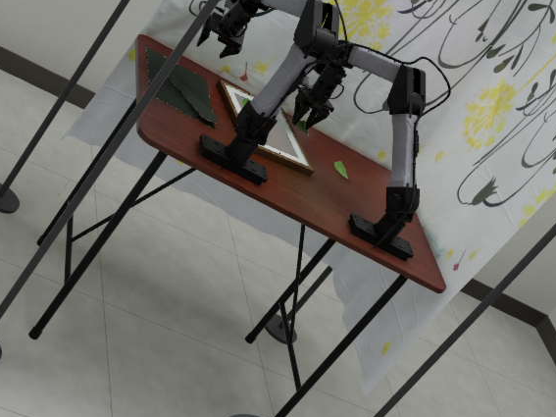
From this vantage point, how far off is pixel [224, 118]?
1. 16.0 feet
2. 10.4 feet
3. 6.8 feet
2.
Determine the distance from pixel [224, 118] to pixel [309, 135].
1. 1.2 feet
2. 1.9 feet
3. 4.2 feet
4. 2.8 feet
1.
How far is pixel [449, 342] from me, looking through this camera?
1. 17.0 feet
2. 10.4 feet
2.
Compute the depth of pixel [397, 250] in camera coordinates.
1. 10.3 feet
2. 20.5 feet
1.
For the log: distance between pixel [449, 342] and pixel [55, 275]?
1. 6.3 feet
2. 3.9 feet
2.
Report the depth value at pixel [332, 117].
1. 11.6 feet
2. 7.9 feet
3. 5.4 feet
1.
